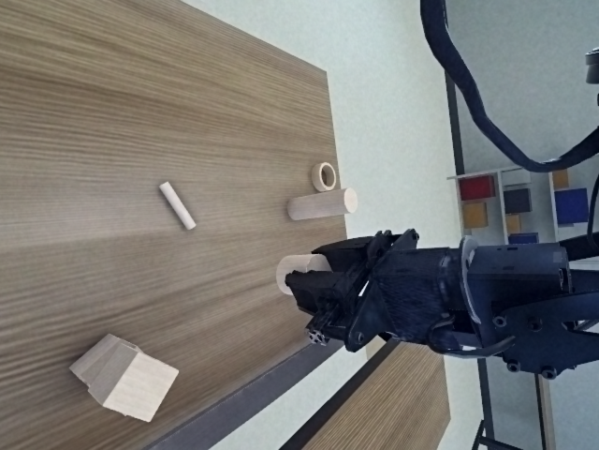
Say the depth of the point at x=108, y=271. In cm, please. Approx. 23.7 cm.
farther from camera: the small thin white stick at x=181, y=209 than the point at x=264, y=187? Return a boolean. False
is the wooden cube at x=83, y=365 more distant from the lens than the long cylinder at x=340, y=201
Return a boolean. False
